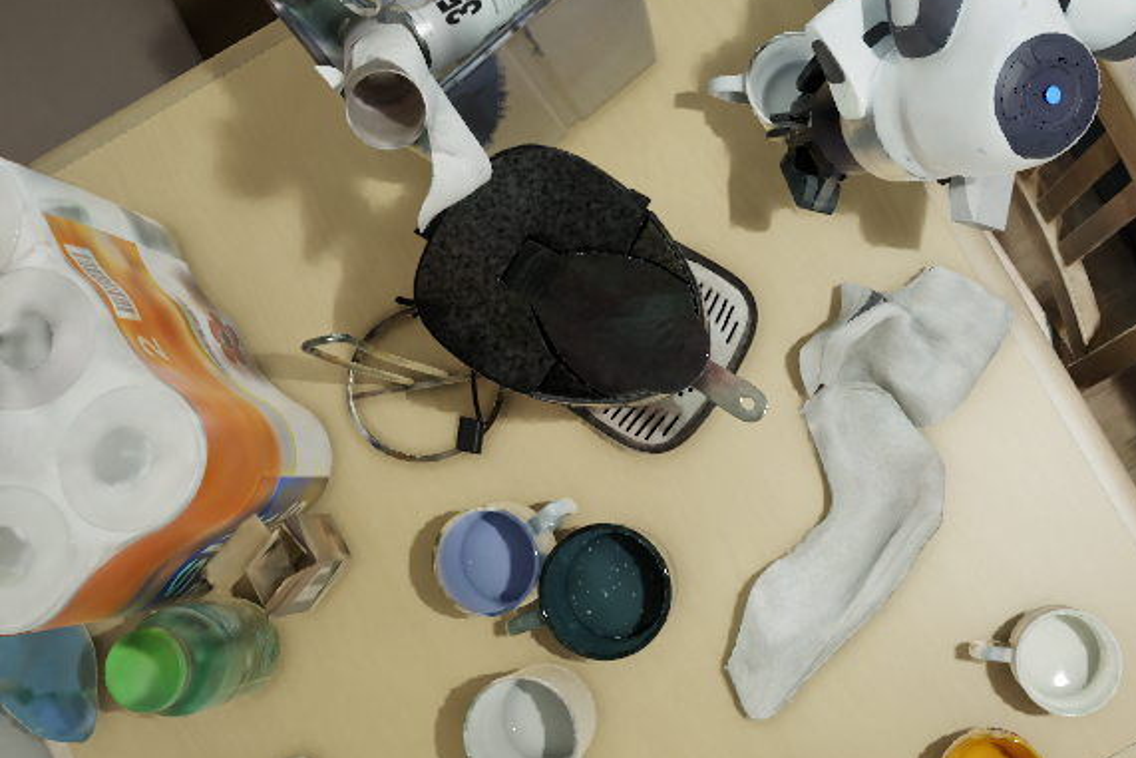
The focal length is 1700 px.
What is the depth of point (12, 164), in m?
1.221
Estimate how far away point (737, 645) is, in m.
1.357
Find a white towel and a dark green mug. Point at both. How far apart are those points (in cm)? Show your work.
White towel: pixel (912, 343), depth: about 132.8 cm
Dark green mug: pixel (577, 593), depth: about 140.7 cm
Offset across the image: about 33.7 cm
Depth offset = 140.7 - 132.8 = 7.9 cm
Distance = sqrt(offset across the image^2 + depth offset^2) = sqrt(33.7^2 + 7.9^2) = 34.6 cm
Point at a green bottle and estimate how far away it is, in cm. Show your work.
Pixel: (223, 657)
Edge pixels: (199, 602), (222, 706)
Size in pixels = sqrt((222 - 199)^2 + (706 - 602)^2) = 107 px
True size: about 8.3 cm
Depth = focal length * true size / size in pixels = 1700 * 8.3 / 107 = 131.9 cm
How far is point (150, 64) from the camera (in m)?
1.750
